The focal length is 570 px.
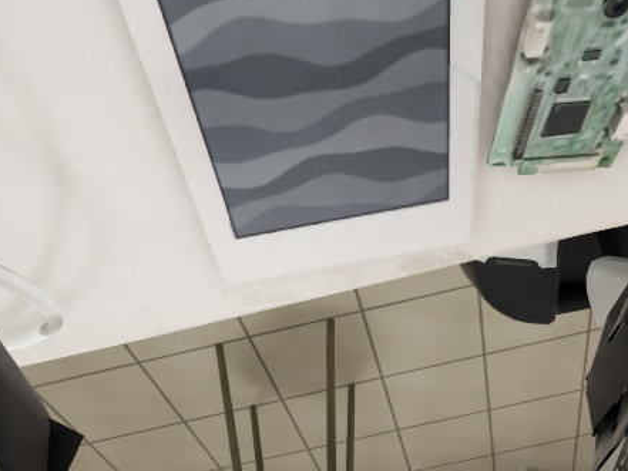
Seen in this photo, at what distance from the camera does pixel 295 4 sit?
0.18 metres

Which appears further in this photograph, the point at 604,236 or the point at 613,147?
the point at 604,236

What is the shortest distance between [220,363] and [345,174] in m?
1.39

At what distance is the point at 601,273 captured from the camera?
837 millimetres

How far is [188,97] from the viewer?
19.4cm

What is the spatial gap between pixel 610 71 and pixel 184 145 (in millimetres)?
154

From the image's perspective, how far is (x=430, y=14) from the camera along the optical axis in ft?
0.60

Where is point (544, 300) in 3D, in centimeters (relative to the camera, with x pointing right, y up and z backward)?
(43.1, -12.2, -103.9)

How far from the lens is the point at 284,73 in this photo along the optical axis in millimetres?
192

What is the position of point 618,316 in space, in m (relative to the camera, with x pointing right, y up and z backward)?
(0.059, -0.016, -0.107)

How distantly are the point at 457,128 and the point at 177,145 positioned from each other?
10.3 cm

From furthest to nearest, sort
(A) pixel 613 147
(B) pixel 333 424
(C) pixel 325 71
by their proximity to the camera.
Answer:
(B) pixel 333 424 > (A) pixel 613 147 > (C) pixel 325 71

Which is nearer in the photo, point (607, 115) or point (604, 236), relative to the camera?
point (607, 115)

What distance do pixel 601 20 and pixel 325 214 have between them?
11.9 centimetres

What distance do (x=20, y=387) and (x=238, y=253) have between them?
0.436 feet

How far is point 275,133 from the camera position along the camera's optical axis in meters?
0.21

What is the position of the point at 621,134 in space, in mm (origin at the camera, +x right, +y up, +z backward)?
(117, 38, -212)

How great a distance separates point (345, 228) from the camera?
237 millimetres

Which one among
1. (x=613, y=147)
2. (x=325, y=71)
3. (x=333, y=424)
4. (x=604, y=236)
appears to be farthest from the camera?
(x=333, y=424)

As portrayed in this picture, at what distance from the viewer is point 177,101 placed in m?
0.20

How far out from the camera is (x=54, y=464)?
4.57 inches

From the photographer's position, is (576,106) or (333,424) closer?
(576,106)

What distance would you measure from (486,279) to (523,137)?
2.775ft
